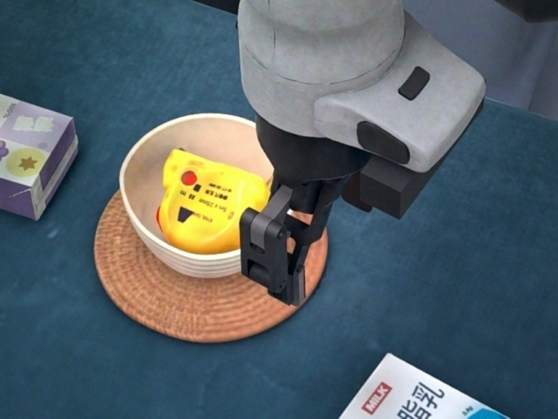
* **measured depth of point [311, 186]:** 48.6 inches.
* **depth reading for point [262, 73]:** 45.4 inches.
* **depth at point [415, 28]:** 46.3 inches.
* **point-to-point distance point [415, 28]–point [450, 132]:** 2.5 inches.
